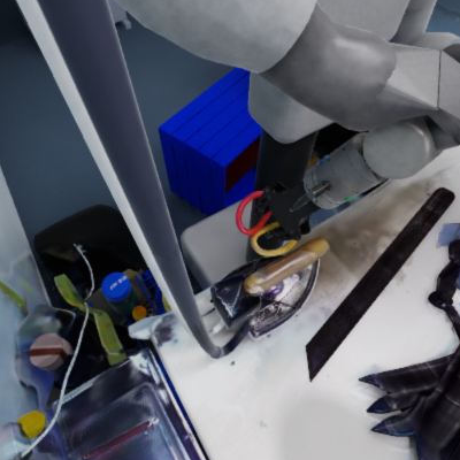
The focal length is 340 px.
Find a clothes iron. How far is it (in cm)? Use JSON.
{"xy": [266, 303], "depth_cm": 65.0}
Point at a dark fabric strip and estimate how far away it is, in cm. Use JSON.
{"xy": [362, 292], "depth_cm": 68.5}
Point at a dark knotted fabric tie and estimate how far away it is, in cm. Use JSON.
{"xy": [446, 277], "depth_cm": 68.3}
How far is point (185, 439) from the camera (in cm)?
56.8
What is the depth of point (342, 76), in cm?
24.5
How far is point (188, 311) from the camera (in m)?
0.287
